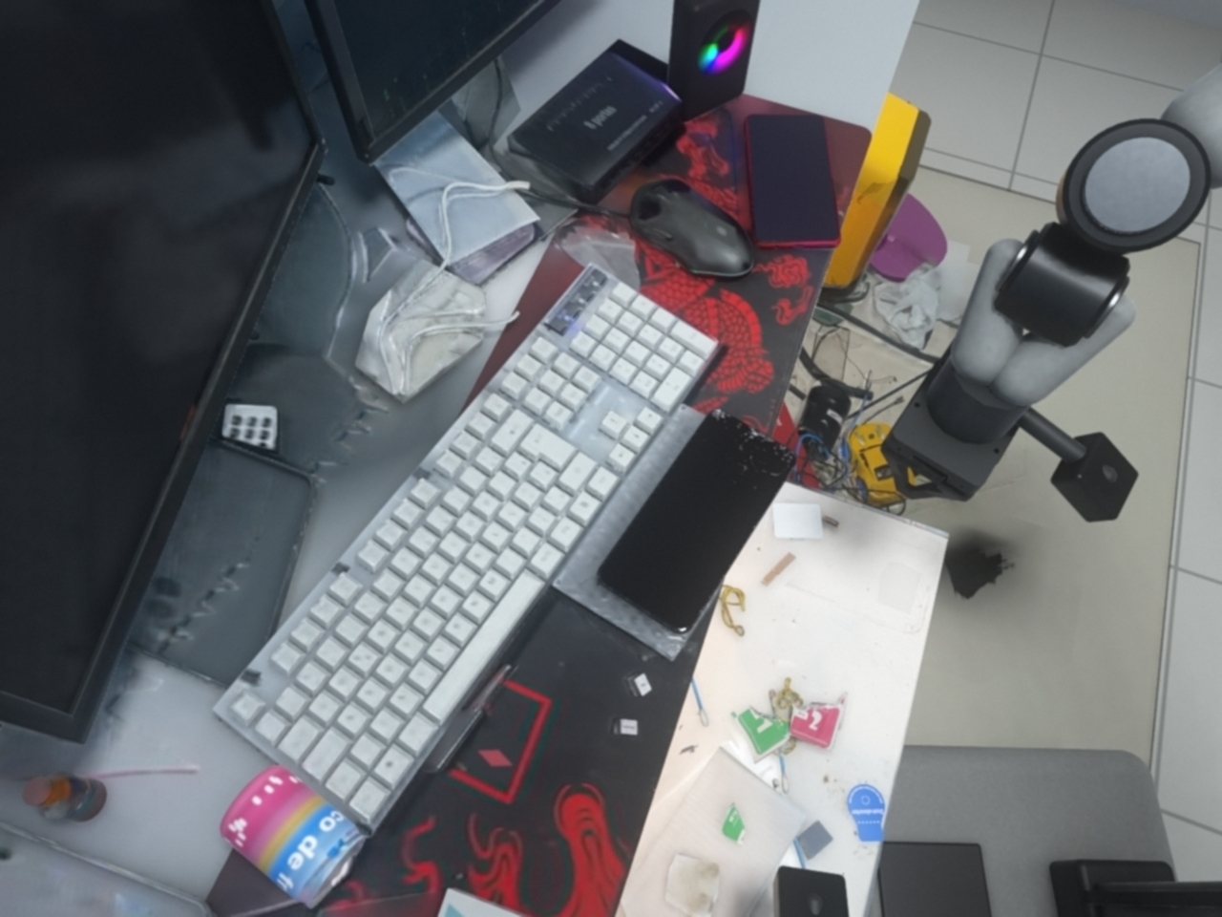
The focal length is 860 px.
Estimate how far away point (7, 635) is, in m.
0.422
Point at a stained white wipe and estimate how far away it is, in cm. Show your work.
Location: (687, 895)
Opposite edges: (668, 879), (717, 893)
Size in pixels = sqrt((717 - 668)^2 + (893 - 879)^2) = 51 px
Physical size: about 3.8 cm
Depth = focal length * physical size / size in pixels = 860 * 3.8 / 51 = 64.1 cm
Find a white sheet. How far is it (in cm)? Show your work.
Location: (752, 796)
Opposite edges: (665, 825), (762, 892)
Size in pixels = sqrt((762 - 665)^2 + (892 - 825)^2) = 118 px
Physical size: about 8.6 cm
Depth = focal length * physical size / size in pixels = 860 * 8.6 / 118 = 62.7 cm
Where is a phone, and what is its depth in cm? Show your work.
Location: (780, 190)
Opposite edges: (747, 184), (833, 178)
Size in pixels = sqrt((833 - 747)^2 + (184 - 178)^2) = 86 px
Physical size: about 7.7 cm
Depth = focal length * physical size / size in pixels = 860 * 7.7 / 86 = 77.0 cm
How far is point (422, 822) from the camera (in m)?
0.536
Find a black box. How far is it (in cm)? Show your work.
Location: (586, 152)
Opposite edges: (564, 86), (638, 164)
Size in pixels = sqrt((638 - 564)^2 + (164 - 86)^2) = 108 px
Physical size: about 10.2 cm
Depth = focal length * physical size / size in pixels = 860 * 10.2 / 108 = 81.2 cm
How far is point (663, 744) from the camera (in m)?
0.559
